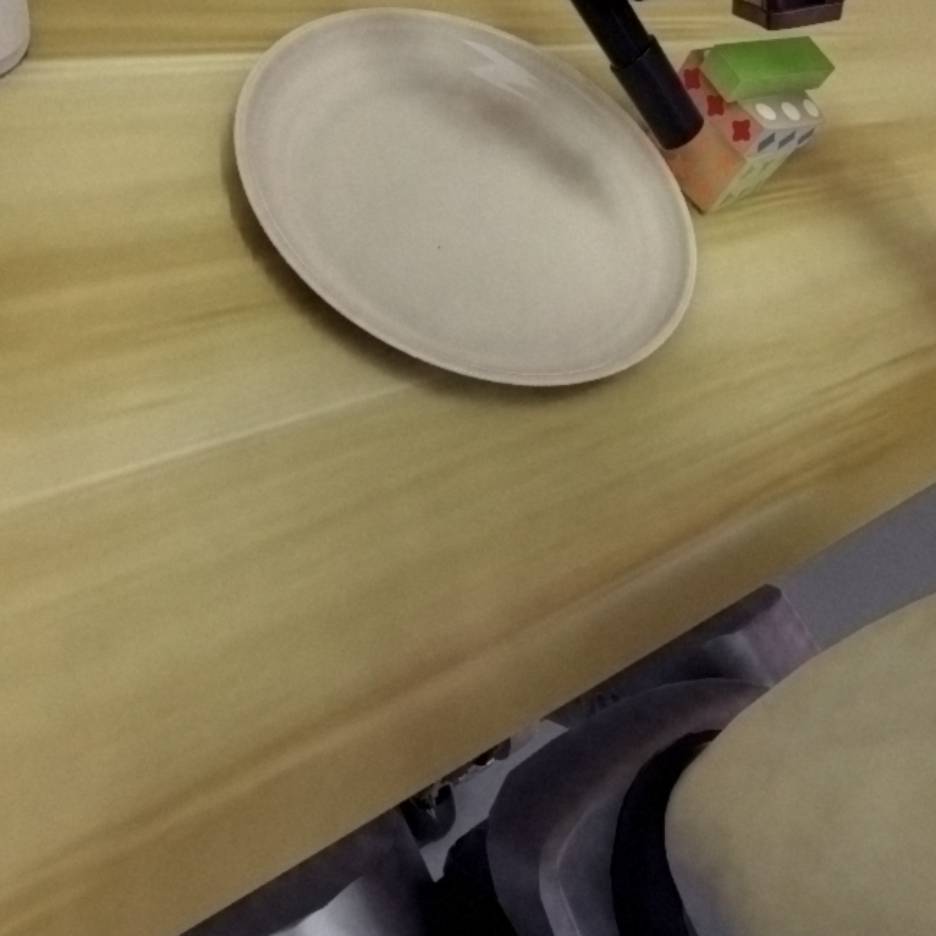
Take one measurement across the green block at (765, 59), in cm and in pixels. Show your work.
True size: about 2.5 cm
Edges: (763, 40), (771, 95)
Size in pixels = sqrt((771 - 763)^2 + (95 - 40)^2) = 56 px
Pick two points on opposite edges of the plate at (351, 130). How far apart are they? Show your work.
True size: about 19.5 cm
Edges: (243, 86), (686, 307)
Size in pixels = sqrt((686 - 243)^2 + (307 - 86)^2) = 495 px
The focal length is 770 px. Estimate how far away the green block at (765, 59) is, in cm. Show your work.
Depth = focal length * true size / size in pixels = 770 * 2.5 / 56 = 34.4 cm
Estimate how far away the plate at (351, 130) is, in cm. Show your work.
Depth = focal length * true size / size in pixels = 770 * 19.5 / 495 = 30.3 cm
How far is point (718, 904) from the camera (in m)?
0.150
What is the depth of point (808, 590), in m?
1.316
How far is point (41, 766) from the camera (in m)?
0.186
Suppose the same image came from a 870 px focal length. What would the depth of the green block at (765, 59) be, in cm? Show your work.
Depth = focal length * true size / size in pixels = 870 * 2.5 / 56 = 38.8 cm
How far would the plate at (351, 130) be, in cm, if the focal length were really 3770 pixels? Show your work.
Depth = focal length * true size / size in pixels = 3770 * 19.5 / 495 = 148.5 cm
